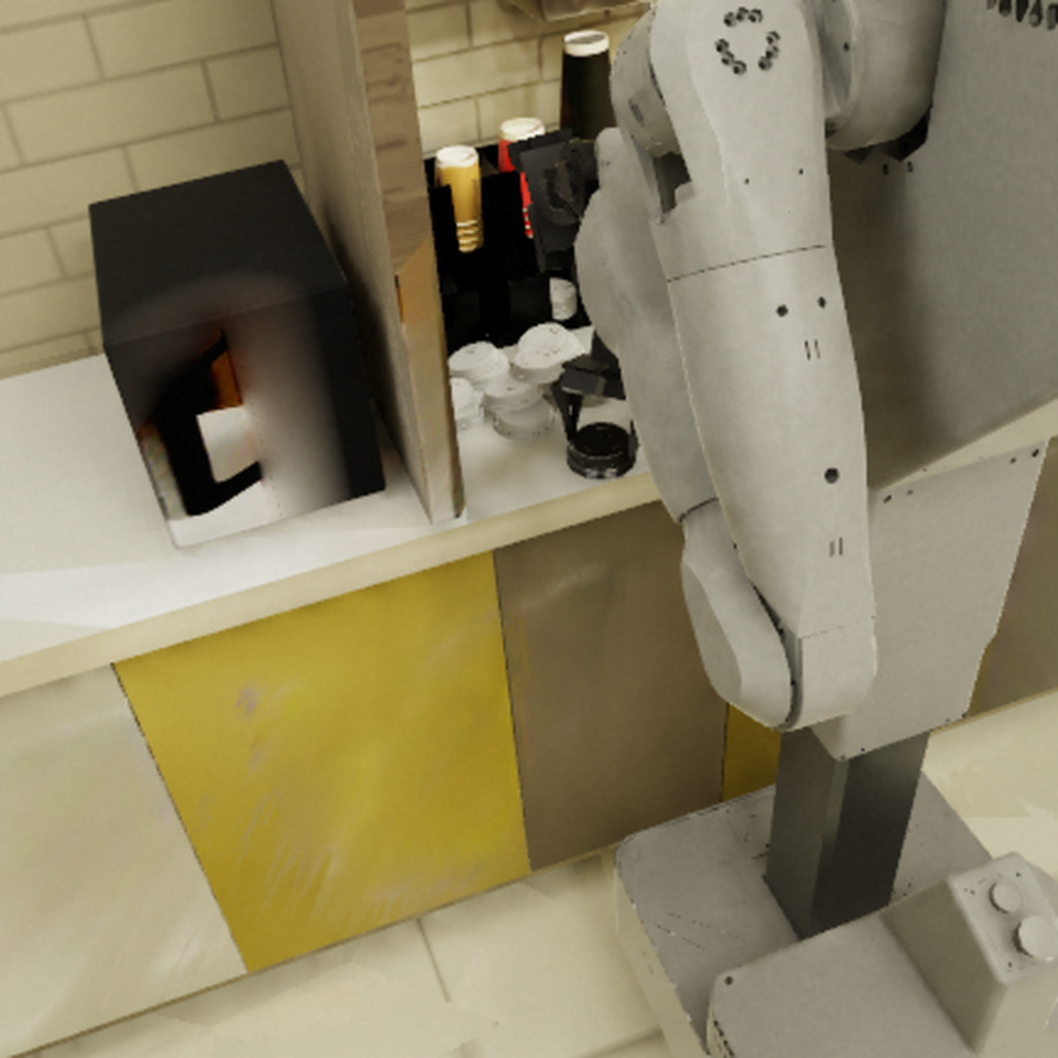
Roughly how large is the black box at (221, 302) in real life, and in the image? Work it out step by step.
True size ≈ 45.2 cm
Edges: (187, 181), (284, 519)
Apparent size = √((284 - 187)² + (519 - 181)²) = 352 px
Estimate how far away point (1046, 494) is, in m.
1.576
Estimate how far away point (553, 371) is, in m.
1.408
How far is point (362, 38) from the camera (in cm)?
93.2
